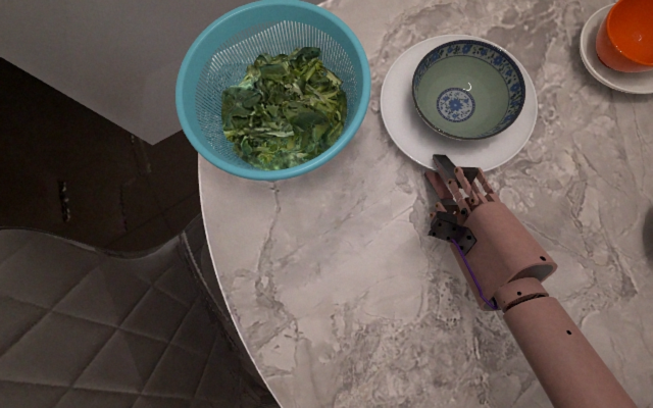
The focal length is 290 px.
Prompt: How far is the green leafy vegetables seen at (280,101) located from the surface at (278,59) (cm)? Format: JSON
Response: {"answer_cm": 7.9}

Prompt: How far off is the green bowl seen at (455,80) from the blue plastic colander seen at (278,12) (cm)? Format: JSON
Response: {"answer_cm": 28.6}

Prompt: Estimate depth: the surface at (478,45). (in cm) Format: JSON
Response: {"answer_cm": 41.7}

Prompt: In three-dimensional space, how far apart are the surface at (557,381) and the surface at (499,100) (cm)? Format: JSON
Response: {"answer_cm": 36.4}

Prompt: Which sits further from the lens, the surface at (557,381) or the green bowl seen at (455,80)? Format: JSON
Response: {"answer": "green bowl seen at (455,80)"}

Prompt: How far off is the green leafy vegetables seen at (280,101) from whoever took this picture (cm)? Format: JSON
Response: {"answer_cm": 44.4}

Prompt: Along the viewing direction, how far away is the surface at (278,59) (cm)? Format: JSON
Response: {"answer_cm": 46.7}

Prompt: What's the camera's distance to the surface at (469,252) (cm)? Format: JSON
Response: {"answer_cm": 31.6}

